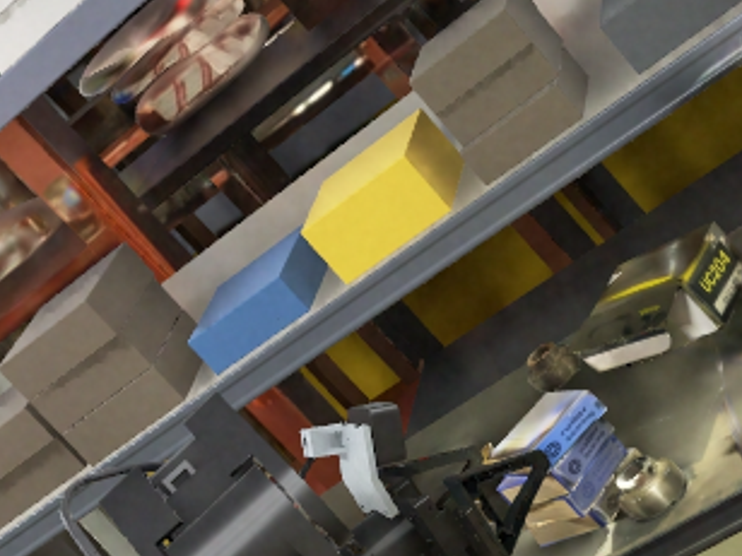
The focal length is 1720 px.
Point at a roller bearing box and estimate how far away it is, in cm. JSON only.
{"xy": [593, 482], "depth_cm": 124.7}
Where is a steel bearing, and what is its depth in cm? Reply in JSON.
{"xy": [649, 487], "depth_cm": 120.0}
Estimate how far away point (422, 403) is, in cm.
254.4
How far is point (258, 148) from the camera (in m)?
2.592
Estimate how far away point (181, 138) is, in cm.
239.1
